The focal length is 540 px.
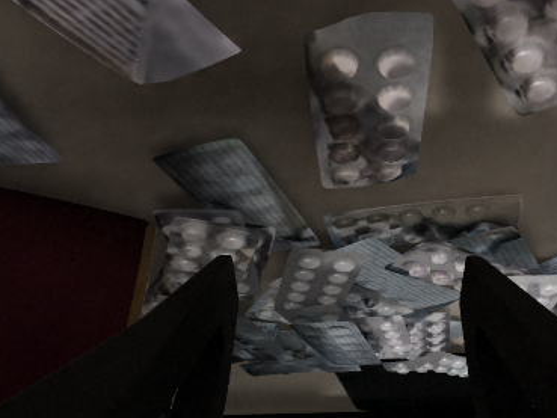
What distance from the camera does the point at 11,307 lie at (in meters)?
0.197

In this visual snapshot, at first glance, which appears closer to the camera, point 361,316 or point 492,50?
point 492,50

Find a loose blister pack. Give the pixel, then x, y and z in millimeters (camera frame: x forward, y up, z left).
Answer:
[358, 119], at (171, 28, -26)

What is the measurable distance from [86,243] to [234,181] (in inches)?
2.59

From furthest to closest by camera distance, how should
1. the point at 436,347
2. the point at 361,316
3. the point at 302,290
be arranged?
the point at 436,347 > the point at 361,316 > the point at 302,290

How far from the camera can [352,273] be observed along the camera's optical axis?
0.824ft

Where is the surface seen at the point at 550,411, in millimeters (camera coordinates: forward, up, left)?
(69, -27, -36)

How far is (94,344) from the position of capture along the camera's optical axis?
203mm

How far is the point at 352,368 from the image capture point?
377 millimetres

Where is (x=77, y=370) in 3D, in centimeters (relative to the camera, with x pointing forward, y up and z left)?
(7.2, -2.1, 2.5)

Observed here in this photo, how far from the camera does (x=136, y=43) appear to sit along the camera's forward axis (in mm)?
149

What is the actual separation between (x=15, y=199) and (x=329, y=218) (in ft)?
0.402

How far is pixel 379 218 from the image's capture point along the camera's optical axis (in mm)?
220

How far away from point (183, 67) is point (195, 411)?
3.79 inches

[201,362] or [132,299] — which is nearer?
[201,362]

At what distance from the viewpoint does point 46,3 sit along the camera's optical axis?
0.139 meters

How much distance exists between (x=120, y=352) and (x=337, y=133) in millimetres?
113

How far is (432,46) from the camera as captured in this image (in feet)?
0.469
